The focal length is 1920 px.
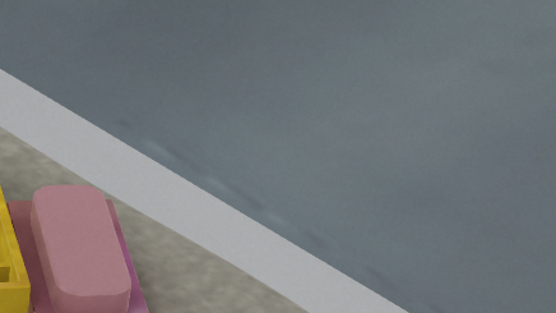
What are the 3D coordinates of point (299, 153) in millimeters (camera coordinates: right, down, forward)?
(20, -2, 1856)

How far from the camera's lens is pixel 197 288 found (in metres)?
0.29

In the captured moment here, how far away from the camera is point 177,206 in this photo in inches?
15.60

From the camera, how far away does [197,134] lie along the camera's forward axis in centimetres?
185.7

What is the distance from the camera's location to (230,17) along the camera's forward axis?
81.49 inches

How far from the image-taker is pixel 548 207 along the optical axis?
184.3cm

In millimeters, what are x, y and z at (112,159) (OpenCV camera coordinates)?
(-35, 1, 408)

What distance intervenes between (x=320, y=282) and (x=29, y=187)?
0.09 meters

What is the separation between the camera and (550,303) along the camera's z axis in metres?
1.71

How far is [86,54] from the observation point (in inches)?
76.96

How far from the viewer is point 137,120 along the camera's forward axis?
1862mm

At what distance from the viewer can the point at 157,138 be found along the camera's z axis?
184.0cm

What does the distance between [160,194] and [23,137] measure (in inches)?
1.33

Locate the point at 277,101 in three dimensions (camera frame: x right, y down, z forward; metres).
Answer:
(-0.001, -0.055, 1.934)
